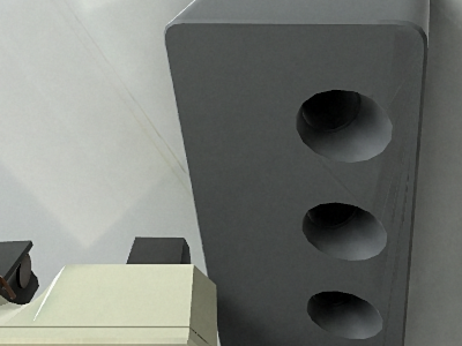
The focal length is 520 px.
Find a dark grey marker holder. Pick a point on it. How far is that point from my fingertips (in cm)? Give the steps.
Where the fingertips would meet: pixel (241, 286), depth ~ 13.9 cm
Dark grey marker holder: pixel (293, 58), depth ~ 9.3 cm
Forward = object depth - fingertip depth = 9.3 - 13.9 = -4.6 cm
Right of the fingertips ~ 0.7 cm
Down from the fingertips ~ -5.7 cm
Total distance = sqrt(forward**2 + right**2 + down**2) = sqrt((-4.6)**2 + 0.7**2 + (-5.7)**2) = 7.4 cm
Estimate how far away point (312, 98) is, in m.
0.116
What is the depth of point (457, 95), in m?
0.122
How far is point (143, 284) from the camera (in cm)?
8.9
